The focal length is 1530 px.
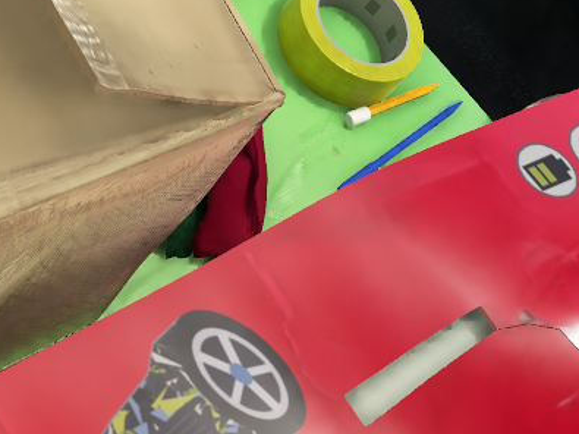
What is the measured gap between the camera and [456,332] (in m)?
0.84

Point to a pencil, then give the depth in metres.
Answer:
[364,112], 1.194 metres

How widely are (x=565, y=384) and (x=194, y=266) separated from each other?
0.34 metres

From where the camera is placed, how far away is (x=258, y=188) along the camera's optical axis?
108.3 centimetres

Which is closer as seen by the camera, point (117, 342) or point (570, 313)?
point (117, 342)

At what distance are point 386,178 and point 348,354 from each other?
0.358 feet

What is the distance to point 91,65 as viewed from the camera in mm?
630

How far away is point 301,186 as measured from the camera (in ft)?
3.77

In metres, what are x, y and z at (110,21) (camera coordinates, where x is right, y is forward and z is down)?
(-0.078, 0.675, -0.085)

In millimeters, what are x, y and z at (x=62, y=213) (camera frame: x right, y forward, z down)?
(-109, 742, -2)

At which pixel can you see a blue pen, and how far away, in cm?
(422, 129), 122.0 cm

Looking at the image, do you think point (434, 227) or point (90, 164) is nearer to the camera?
point (90, 164)

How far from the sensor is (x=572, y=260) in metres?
0.87

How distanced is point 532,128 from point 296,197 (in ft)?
0.83

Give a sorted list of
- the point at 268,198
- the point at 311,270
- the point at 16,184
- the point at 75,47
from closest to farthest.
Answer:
the point at 75,47 < the point at 16,184 < the point at 311,270 < the point at 268,198

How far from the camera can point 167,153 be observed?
75.1cm

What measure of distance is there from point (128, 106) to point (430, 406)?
226 millimetres

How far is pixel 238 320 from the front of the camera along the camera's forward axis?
2.612 ft

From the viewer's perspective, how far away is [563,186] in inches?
36.01
